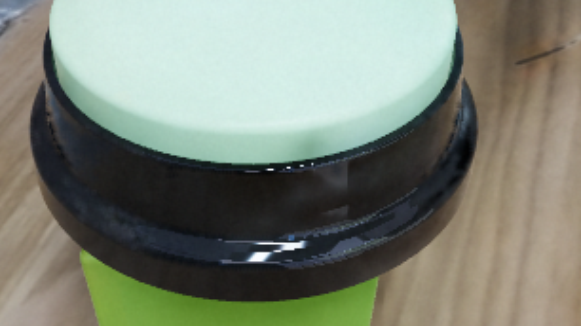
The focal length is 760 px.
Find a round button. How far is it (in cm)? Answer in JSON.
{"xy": [333, 42], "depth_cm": 12.2}
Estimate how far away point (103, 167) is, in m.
0.124
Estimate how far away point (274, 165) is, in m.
0.114
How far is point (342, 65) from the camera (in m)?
0.118
